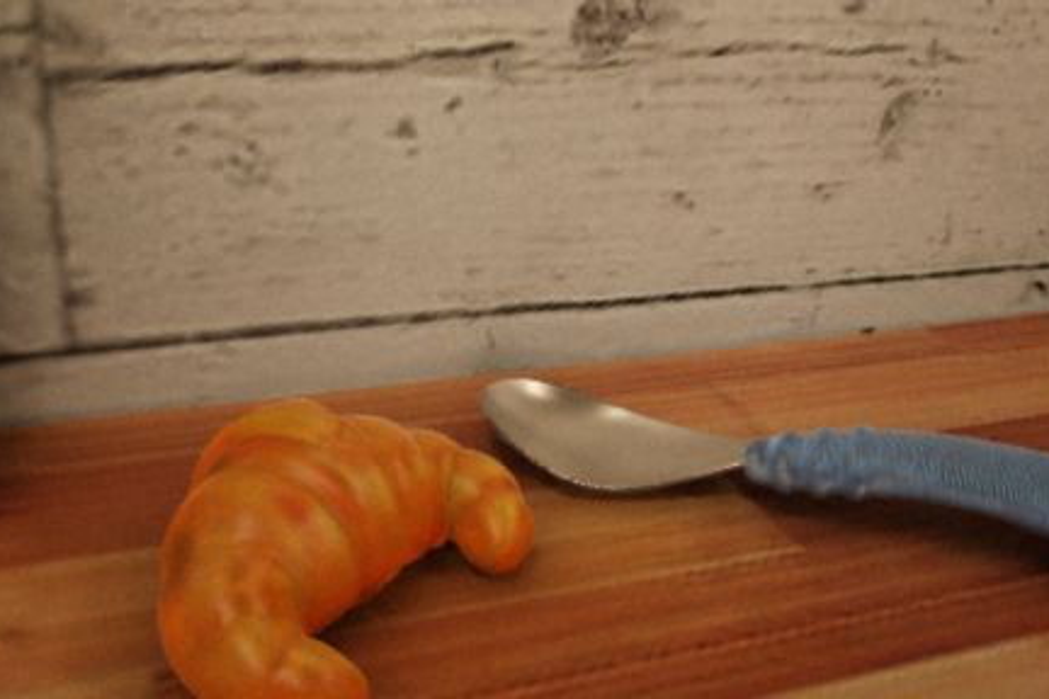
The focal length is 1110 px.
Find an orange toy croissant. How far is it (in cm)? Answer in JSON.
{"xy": [312, 542], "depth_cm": 14.5}
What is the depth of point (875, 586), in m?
0.173
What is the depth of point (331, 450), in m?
0.153
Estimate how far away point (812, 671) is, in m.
0.153
